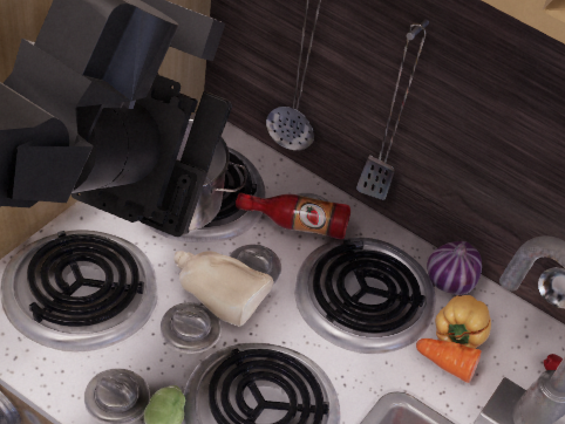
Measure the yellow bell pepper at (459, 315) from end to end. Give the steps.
Physical size ~ 4.9 cm
Opposite edges: (436, 315), (489, 315)
Size in the image = 489 - 436 = 53 px
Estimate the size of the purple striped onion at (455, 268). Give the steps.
Physical size ~ 5.2 cm
Opposite edges: (426, 268), (481, 268)
Size in the image = 481 - 426 = 55 px
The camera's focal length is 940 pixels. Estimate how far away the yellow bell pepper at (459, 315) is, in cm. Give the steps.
Distance from the camera = focal length * physical size / size in the image = 940 * 4.9 / 53 = 86.9 cm
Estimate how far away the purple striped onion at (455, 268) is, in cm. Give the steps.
Distance from the camera = focal length * physical size / size in the image = 940 * 5.2 / 55 = 88.9 cm
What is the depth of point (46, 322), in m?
0.823
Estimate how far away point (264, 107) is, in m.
0.980
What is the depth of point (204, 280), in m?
0.841
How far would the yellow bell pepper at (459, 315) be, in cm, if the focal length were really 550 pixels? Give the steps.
Distance from the camera = focal length * physical size / size in the image = 550 * 4.9 / 53 = 50.8 cm
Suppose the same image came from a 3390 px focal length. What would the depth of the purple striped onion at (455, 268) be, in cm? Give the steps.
Distance from the camera = focal length * physical size / size in the image = 3390 * 5.2 / 55 = 320.5 cm
